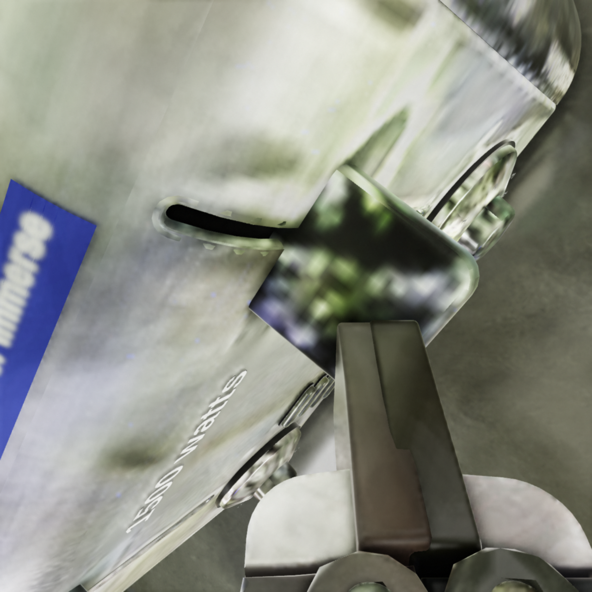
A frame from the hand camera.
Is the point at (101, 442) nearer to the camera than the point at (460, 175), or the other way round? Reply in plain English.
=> The point at (101, 442) is the nearer one.
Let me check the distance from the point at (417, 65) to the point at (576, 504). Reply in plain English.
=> Just about 21 centimetres.
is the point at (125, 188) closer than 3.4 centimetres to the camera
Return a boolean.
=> false
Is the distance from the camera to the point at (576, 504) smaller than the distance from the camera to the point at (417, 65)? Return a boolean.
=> false
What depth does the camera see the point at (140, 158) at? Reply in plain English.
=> 7 centimetres from the camera.
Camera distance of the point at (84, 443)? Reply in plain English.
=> Close to 11 centimetres.
